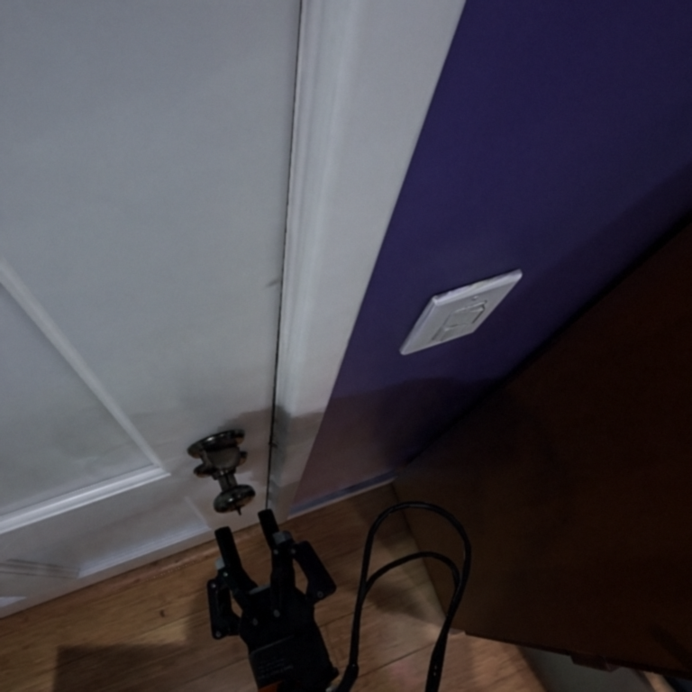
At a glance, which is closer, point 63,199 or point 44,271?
point 63,199

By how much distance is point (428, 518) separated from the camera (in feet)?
4.84

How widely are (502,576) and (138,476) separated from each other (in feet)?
2.36

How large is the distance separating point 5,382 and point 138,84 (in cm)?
27.0

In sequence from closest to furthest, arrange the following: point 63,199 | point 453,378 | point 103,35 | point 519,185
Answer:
point 103,35, point 63,199, point 519,185, point 453,378

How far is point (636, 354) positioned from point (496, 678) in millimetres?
1236

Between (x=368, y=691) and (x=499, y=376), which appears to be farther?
(x=368, y=691)

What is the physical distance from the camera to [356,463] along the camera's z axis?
1.23 meters

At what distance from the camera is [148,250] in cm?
28.9

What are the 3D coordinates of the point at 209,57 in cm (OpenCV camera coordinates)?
(-4.3, -9.1, 20.0)

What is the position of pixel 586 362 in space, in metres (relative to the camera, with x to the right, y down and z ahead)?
(0.270, 0.019, 0.711)

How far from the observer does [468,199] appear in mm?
366

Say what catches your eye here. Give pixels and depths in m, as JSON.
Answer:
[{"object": "light switch", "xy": [497, 289], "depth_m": 0.512}]

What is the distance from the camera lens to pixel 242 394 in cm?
54.9

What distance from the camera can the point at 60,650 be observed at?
57.56 inches

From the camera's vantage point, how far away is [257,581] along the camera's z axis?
1568mm

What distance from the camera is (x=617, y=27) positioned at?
26.9cm

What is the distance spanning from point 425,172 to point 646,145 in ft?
0.54
